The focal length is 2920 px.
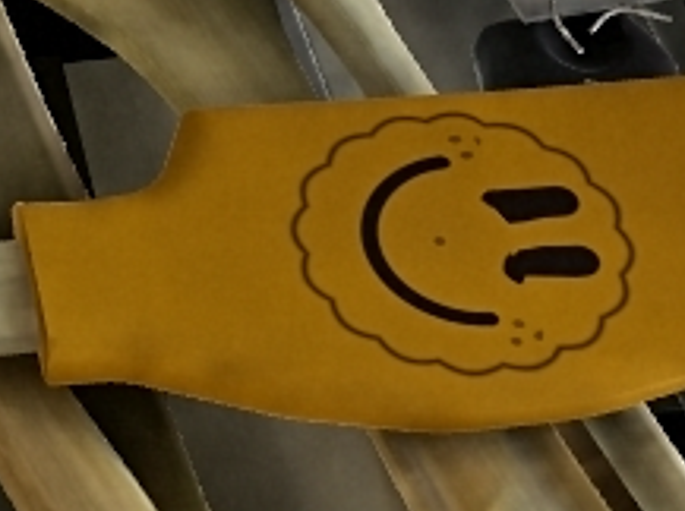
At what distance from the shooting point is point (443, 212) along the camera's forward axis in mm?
420

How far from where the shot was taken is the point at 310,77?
1.508ft

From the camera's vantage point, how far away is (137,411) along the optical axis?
1.347 ft

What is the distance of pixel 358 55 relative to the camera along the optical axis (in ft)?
1.47

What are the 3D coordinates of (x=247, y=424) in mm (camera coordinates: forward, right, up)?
(462, -15, -27)

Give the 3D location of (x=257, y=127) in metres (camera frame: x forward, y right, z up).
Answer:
(0.426, -0.012, 0.019)

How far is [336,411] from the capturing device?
0.40 meters

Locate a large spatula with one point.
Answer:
(273, 247)

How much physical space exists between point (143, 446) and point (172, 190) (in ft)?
0.12

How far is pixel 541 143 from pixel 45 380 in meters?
0.08

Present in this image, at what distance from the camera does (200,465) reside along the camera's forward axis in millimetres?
459

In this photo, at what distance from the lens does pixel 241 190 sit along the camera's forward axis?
1.372 feet

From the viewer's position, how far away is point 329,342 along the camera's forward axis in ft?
1.32
